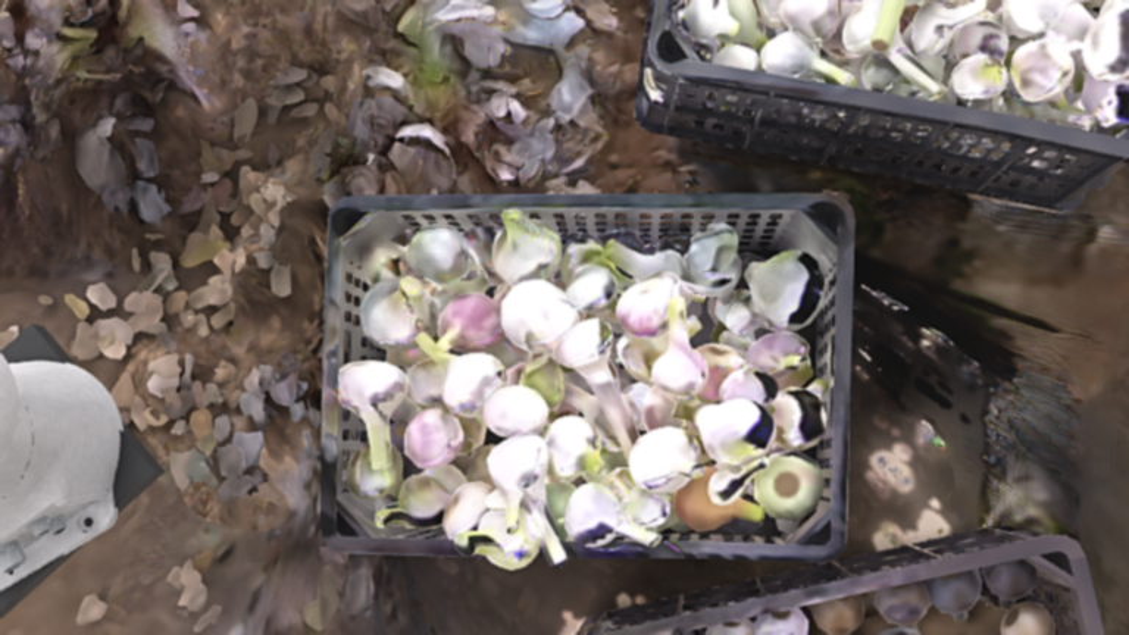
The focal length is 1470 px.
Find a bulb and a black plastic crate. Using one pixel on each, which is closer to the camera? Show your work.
Bulb: pixel (581, 440), depth: about 117.6 cm
Black plastic crate: pixel (1019, 181), depth: about 139.2 cm
Compare the depths: 117.6 < 139.2
Closer to the camera: bulb
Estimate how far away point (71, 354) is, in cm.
144.8
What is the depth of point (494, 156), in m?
1.422
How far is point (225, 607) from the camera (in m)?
1.418
